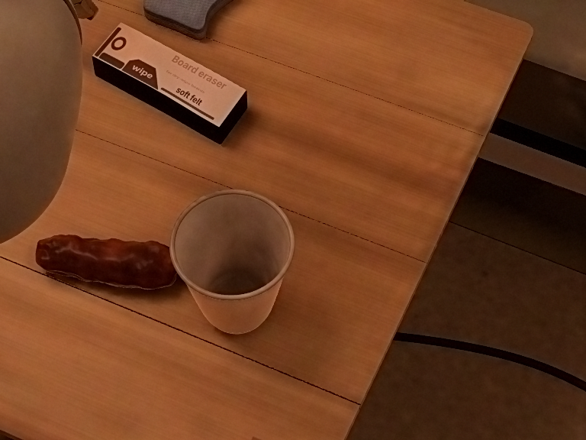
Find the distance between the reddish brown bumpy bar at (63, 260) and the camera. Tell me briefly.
Roughly 1.23 m from the viewpoint.

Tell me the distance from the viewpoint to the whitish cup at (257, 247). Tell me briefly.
About 1.21 m from the camera.

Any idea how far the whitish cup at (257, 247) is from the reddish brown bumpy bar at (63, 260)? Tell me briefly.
approx 0.18 m

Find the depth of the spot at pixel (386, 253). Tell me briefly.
It's about 1.27 m away.

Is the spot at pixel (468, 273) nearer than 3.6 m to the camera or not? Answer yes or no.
Yes.

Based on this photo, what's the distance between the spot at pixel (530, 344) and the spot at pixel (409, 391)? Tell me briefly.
Around 0.17 m, point to point.

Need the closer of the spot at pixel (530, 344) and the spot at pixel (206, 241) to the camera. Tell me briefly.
the spot at pixel (206, 241)

